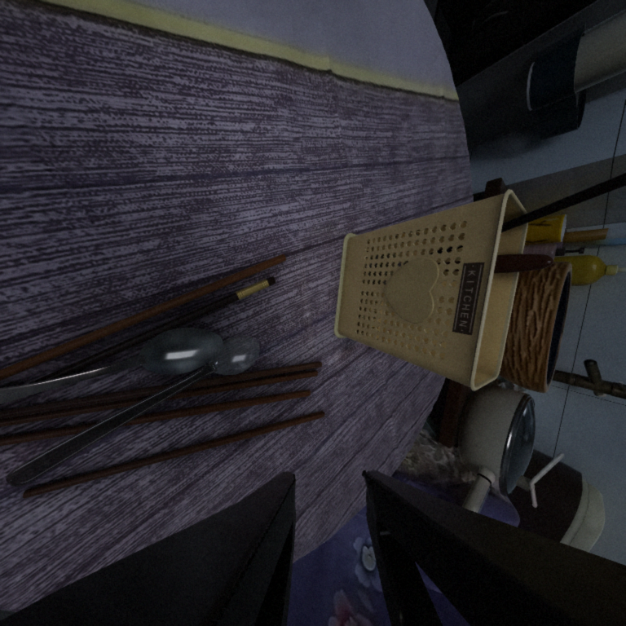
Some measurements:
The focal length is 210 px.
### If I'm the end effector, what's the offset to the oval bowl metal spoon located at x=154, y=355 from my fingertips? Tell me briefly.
About 13.0 centimetres left, 3.7 centimetres up and 9.3 centimetres forward.

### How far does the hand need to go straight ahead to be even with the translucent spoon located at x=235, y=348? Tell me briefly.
13.0 centimetres ahead.

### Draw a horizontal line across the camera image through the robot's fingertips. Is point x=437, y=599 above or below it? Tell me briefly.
Point x=437, y=599 appears below the robot's fingertips in the camera image.

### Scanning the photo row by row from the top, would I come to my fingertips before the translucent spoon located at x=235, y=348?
No.

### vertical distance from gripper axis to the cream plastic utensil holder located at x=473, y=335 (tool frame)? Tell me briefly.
I'd say 5.3 centimetres up.

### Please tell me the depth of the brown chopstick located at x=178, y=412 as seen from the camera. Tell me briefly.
Maybe 17.8 centimetres.

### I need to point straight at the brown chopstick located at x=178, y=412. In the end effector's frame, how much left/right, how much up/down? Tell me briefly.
Move the gripper 11.9 centimetres left and 1.1 centimetres down.

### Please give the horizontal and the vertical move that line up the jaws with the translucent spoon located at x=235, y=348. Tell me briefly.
8.0 centimetres left and 4.2 centimetres up, then it's aligned.

